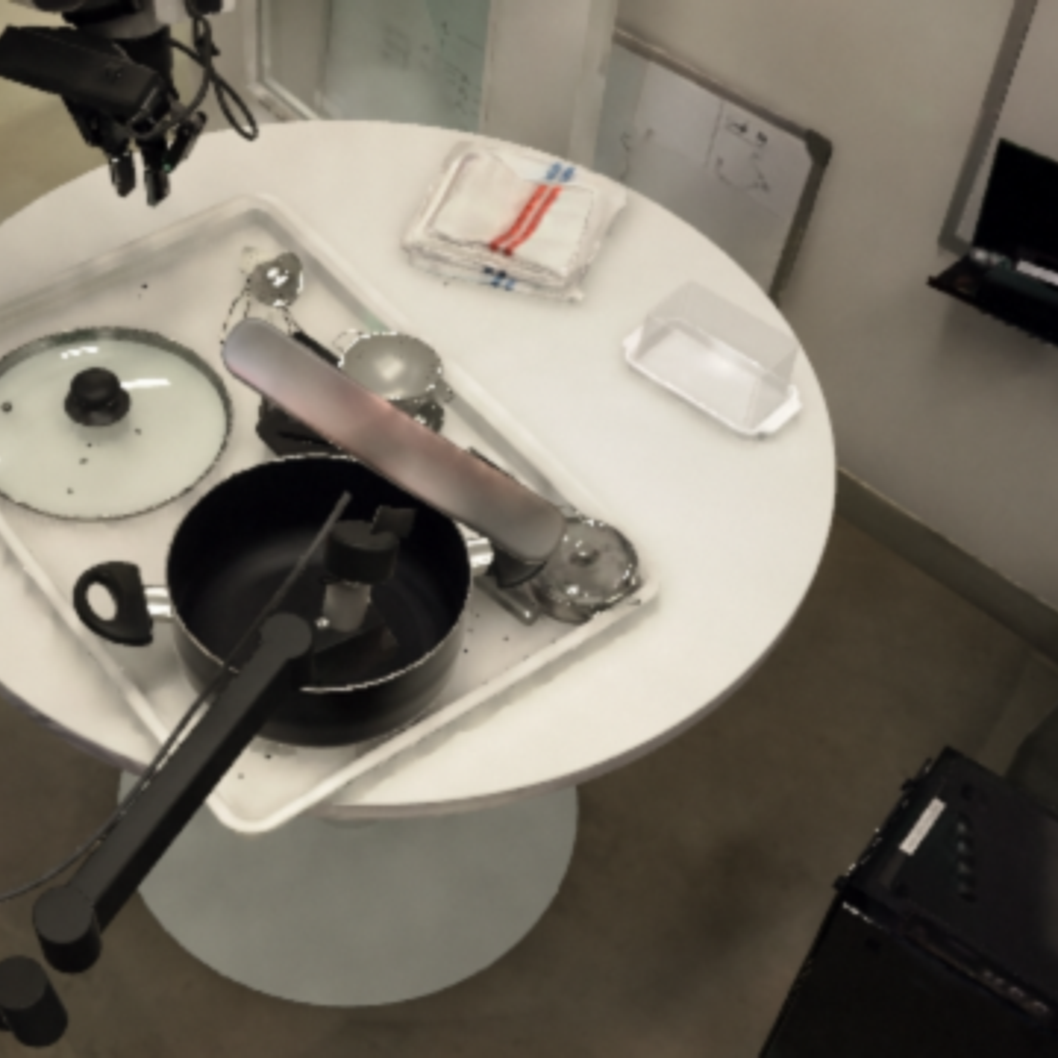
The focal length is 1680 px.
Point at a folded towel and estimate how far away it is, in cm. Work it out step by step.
Position in the image: (498, 218)
Endpoints: (429, 191), (581, 242)
Apparent span = √((581 - 429)² + (242 - 191)²) = 160 px
True span ≈ 17.8 cm
Depth = focal length · true span / apparent span = 1680 · 17.8 / 160 = 186.9 cm
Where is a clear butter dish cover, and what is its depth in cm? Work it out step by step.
Position in the image: (753, 383)
Endpoints: (646, 312), (787, 394)
Apparent span = √((787 - 646)² + (394 - 312)²) = 163 px
True span ≈ 16.2 cm
Depth = focal length · true span / apparent span = 1680 · 16.2 / 163 = 167.0 cm
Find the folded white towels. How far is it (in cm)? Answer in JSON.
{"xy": [442, 265], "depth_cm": 175.2}
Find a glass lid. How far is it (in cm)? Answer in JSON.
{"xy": [77, 454], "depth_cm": 150.1}
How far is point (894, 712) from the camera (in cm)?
230.1
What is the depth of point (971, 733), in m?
2.287
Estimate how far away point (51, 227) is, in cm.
175.7
